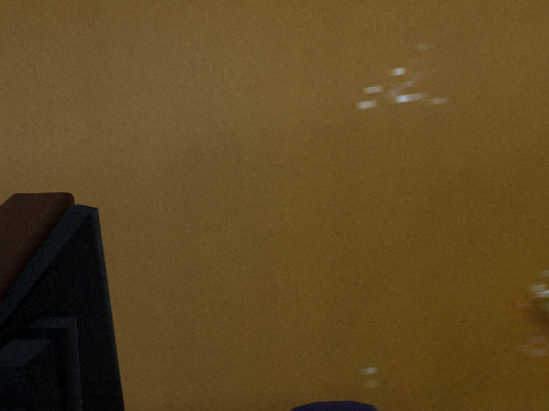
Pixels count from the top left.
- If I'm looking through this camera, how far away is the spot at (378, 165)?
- The range from the camera to the spot at (378, 165) is 16.9 cm.
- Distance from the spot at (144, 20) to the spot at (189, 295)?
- From the spot at (189, 295) to the spot at (144, 20) it is 5.1 cm.
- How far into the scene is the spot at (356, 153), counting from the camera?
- In this image, the depth of the spot at (356, 153) is roughly 16.9 cm.
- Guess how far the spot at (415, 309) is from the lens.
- The spot at (415, 309) sits 17.3 cm from the camera.
